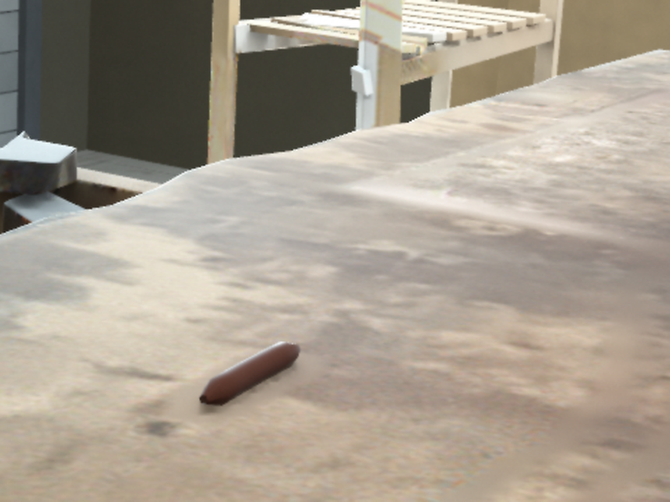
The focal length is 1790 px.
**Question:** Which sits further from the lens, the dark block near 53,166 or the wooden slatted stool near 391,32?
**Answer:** The wooden slatted stool.

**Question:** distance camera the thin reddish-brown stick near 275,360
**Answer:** About 30.8 cm.

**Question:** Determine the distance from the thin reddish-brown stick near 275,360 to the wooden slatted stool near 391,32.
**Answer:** About 195.5 cm.

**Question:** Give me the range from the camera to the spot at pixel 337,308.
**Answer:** About 35.2 cm.

